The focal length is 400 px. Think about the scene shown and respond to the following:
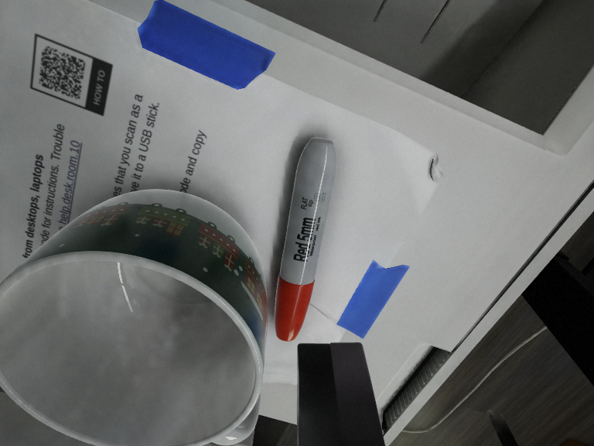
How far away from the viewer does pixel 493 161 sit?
0.22 m

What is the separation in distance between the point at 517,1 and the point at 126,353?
0.32 metres

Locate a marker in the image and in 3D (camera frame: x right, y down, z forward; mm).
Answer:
[315, 187], at (10, -19, 209)

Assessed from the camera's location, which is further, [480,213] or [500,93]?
[500,93]

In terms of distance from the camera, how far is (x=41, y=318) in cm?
20.0

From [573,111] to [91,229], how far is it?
0.797 ft

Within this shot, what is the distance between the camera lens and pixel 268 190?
0.749ft

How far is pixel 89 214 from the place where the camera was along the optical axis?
0.18 m

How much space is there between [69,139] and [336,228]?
158 millimetres

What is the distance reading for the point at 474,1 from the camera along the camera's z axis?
25.1 cm

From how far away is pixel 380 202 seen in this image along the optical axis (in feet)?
0.76

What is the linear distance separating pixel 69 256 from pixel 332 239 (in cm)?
14.5

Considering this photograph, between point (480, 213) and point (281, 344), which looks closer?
point (480, 213)

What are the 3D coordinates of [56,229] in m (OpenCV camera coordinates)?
(-0.147, 0.004, 0.242)

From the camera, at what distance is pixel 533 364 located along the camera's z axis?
167.0 centimetres

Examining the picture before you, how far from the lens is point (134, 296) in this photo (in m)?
0.25

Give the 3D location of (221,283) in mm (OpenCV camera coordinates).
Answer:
(-30, 24, 159)

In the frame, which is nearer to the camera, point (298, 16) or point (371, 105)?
point (371, 105)
